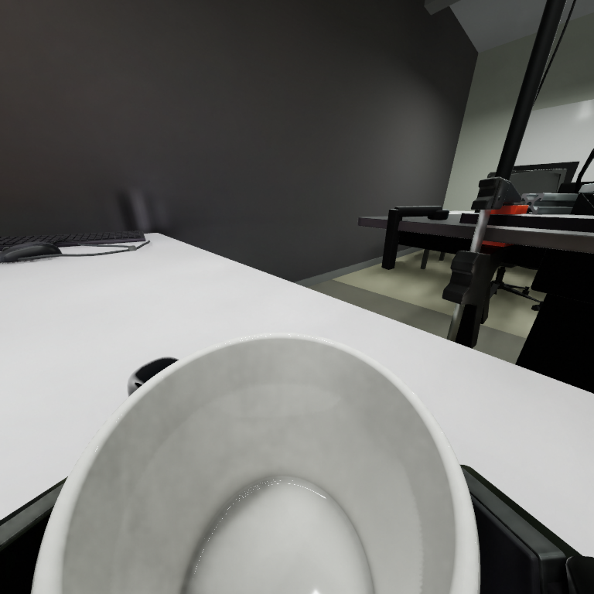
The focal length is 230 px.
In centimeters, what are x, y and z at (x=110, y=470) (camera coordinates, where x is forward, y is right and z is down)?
(5.4, -4.3, 4.0)

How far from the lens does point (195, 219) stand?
5.183 ft

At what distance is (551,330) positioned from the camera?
28.1 centimetres

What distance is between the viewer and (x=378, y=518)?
86mm

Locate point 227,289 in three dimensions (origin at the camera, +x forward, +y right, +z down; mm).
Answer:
(412, -124, -13)

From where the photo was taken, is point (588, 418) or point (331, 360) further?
point (588, 418)

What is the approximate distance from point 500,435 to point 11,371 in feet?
1.334

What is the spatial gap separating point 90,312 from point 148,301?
71 millimetres

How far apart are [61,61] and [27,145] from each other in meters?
0.400

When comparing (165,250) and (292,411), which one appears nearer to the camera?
(292,411)

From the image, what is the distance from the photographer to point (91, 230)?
1.245 m

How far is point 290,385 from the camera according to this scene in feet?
0.333

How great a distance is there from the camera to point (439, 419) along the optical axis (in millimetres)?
170

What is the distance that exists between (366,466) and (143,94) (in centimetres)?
181.6

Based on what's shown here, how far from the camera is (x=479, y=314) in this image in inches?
12.31

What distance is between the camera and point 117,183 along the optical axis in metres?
1.260

